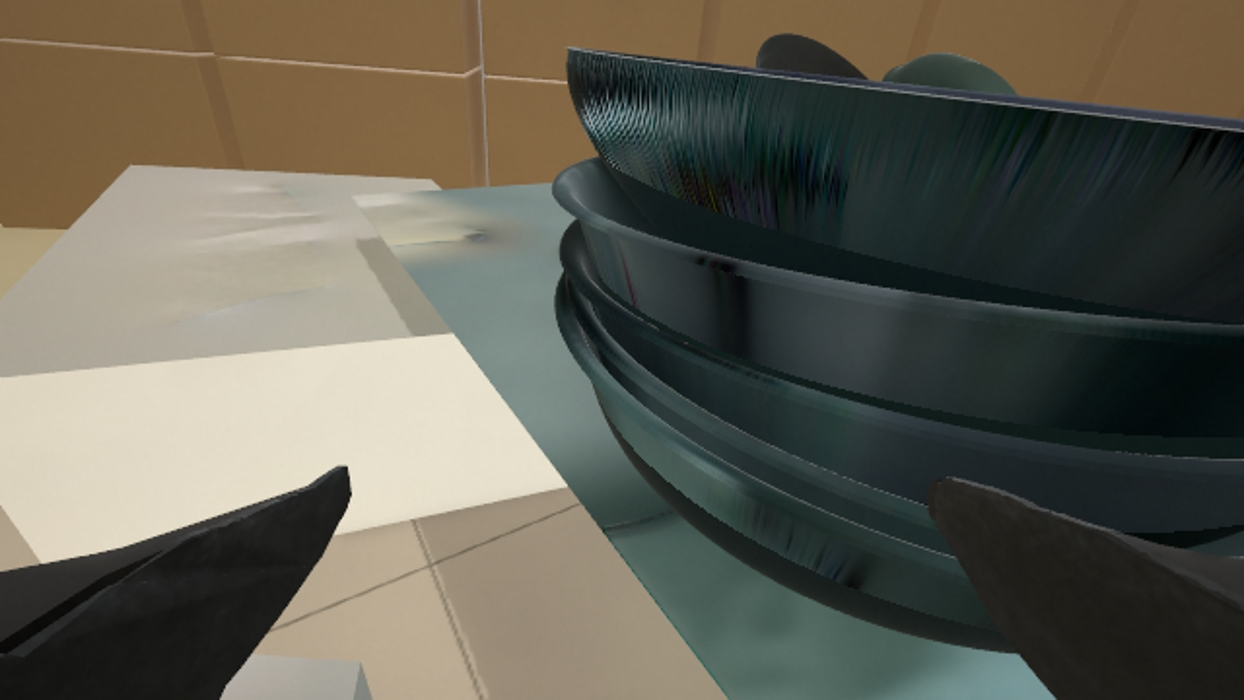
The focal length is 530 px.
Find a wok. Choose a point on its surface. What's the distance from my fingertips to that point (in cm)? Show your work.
Where the fingertips would meet: pixel (628, 473), depth ≈ 8.6 cm
Wok: pixel (922, 582), depth ≈ 14.2 cm
Forward = object depth - fingertip depth = 14.2 - 8.6 = 5.6 cm
Right of the fingertips ≈ 8.0 cm
Down from the fingertips ≈ 4.3 cm
Distance = √(forward² + right² + down²) = √(5.6² + 8.0² + 4.3²) = 10.7 cm
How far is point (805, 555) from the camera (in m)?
0.158
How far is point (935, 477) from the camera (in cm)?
13.4
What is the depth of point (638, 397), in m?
0.194
